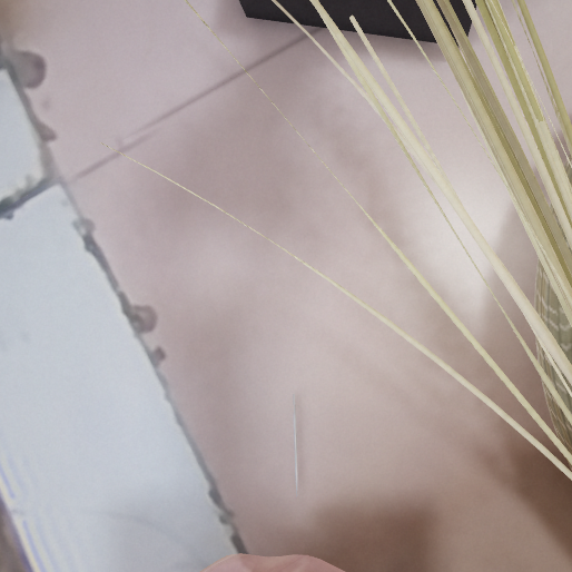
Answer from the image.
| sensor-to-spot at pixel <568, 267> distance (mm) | 196 |
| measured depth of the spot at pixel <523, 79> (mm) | 181 |
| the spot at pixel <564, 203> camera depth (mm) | 186 |
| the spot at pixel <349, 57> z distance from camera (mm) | 174 |
